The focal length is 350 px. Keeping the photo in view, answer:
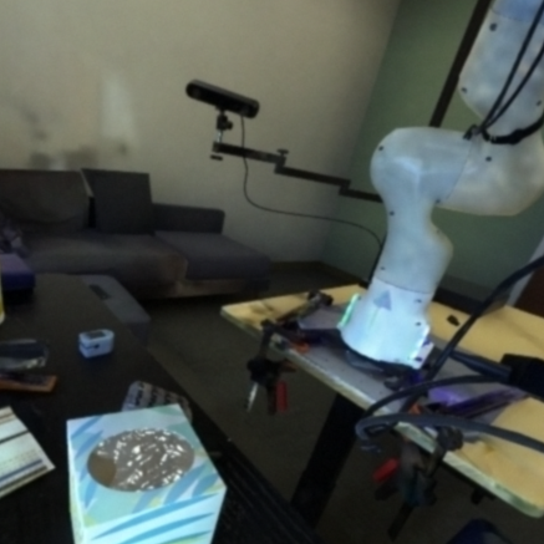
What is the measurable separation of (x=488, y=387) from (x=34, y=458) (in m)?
0.85

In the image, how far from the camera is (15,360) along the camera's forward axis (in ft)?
1.43

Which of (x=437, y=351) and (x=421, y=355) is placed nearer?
(x=421, y=355)

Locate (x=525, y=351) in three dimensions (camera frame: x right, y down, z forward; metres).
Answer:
(0.677, 0.257, 1.094)

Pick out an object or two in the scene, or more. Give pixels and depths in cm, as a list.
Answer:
- tissue box (169, 520): 23.0 cm
- striped card (8, 462): 32.5 cm

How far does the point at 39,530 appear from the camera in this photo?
0.27 meters

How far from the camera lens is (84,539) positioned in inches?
7.48

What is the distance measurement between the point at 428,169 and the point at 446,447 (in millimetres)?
425

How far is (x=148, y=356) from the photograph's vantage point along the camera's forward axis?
63.1 cm

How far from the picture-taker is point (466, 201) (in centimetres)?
66.2

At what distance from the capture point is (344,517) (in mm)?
1201

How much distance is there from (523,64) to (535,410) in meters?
0.60

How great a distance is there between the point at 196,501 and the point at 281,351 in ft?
1.72

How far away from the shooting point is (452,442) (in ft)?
1.74

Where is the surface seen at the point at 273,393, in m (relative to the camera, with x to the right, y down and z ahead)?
(-0.007, 0.297, 0.781)

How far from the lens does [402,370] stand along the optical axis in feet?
2.24
